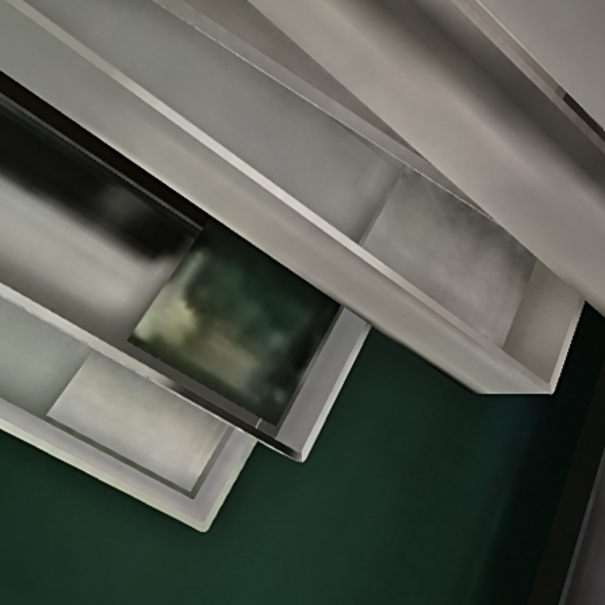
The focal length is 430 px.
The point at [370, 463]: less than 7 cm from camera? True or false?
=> False.
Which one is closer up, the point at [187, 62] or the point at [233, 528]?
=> The point at [187, 62].
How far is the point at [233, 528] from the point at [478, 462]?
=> 10.3 cm.
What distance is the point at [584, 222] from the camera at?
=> 7.8 cm.
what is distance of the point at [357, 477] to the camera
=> 15.4 cm.
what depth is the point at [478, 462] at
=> 17.3 cm.
